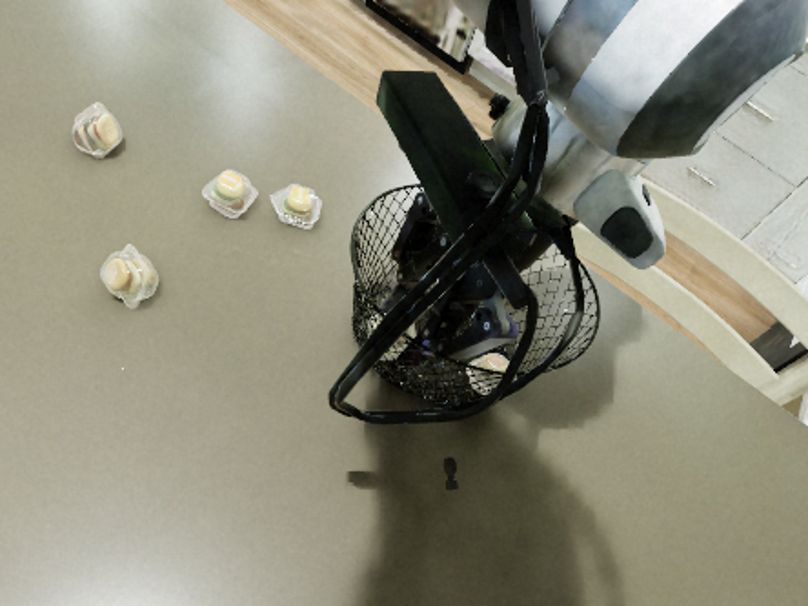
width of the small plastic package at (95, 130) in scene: 4.2 centimetres.
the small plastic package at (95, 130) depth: 47.5 centimetres.
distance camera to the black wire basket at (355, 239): 39.4 centimetres.
